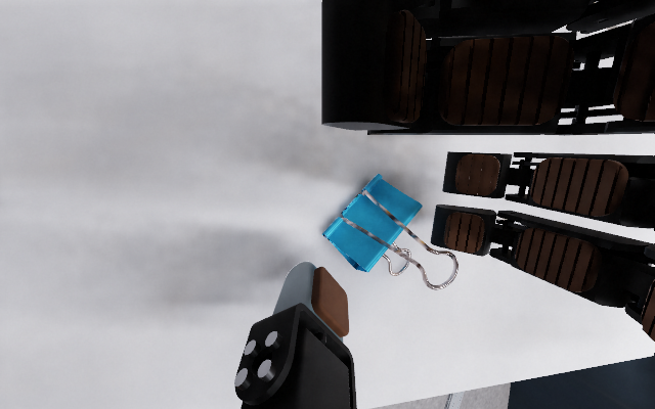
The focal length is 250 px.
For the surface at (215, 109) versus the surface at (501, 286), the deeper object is the surface at (501, 286).
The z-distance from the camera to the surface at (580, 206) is 8.3 centimeters.
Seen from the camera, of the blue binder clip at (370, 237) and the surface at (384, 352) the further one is the surface at (384, 352).
